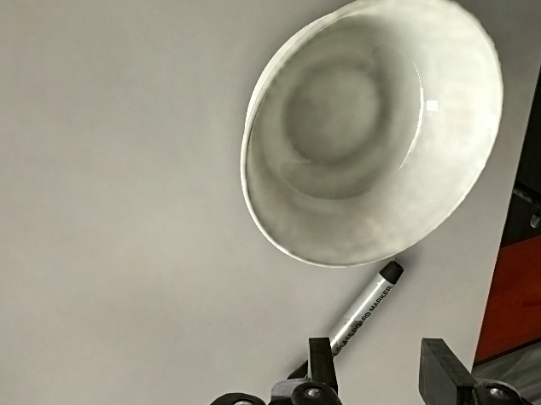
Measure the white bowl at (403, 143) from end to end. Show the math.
Actual span ≈ 12.6 cm
Opposite edges: (243, 193), (500, 64)
Span in pixels = √((500 − 243)² + (193 − 64)²) = 288 px
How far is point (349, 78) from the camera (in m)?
0.235
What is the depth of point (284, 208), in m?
0.239
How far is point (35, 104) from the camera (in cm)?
20.7
